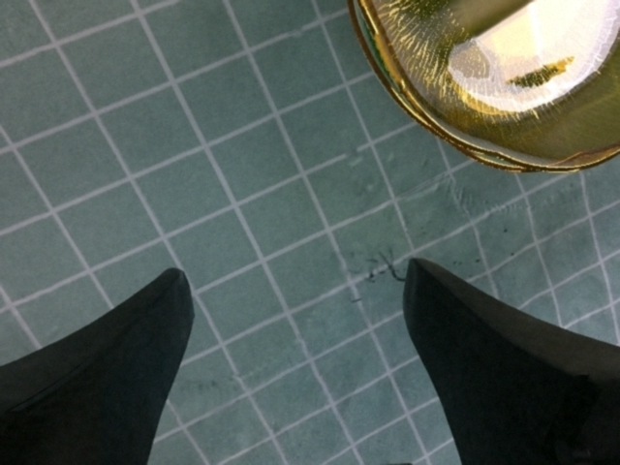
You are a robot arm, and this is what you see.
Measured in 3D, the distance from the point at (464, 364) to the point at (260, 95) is 17.7 centimeters.
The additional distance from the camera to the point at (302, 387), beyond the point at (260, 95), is 3.6 centimeters.
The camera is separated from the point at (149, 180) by 19.8 centimeters.
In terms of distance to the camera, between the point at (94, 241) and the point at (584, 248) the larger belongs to the point at (584, 248).
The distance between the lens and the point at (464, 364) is 8.2 centimeters.
